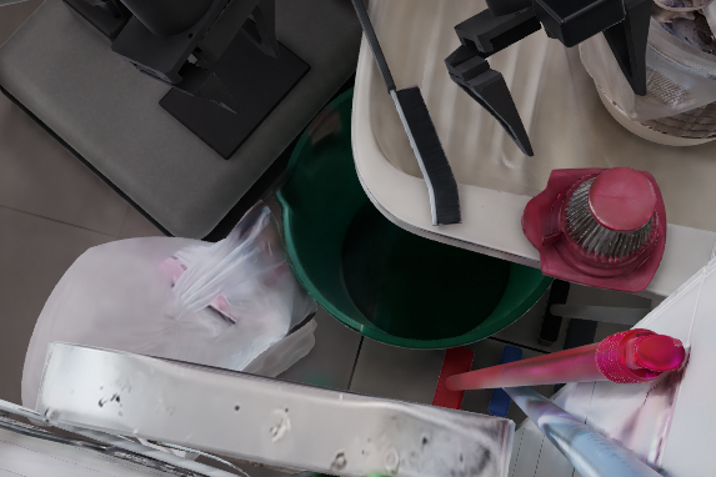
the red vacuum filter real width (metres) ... 0.114
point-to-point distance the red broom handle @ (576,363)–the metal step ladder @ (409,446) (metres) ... 0.130
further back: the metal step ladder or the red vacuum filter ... red vacuum filter
